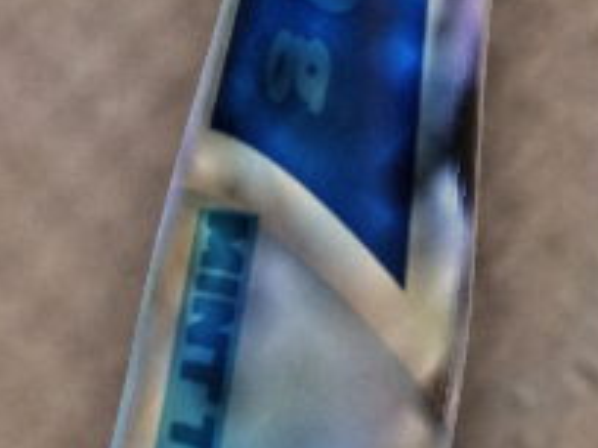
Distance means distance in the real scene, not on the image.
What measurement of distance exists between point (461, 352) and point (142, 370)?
41 mm

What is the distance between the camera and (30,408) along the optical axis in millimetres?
202

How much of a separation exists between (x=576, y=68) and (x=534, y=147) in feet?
0.043

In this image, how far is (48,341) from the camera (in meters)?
0.203

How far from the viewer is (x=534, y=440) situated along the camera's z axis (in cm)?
19.3

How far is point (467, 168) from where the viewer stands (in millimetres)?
177

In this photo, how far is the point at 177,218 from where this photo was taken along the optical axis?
18.1 centimetres

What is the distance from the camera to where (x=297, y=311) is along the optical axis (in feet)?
0.566

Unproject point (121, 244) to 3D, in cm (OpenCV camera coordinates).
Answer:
(-2.5, 0.3, 20.3)

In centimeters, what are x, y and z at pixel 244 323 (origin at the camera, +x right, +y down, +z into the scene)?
(-0.7, 1.2, 17.4)

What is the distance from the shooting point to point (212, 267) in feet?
0.578

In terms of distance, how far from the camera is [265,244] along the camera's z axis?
0.173 meters

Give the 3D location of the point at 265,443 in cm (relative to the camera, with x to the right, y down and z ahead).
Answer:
(-0.4, 2.7, 17.5)

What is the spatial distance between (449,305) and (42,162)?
6.6 centimetres

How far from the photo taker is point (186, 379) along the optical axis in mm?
178
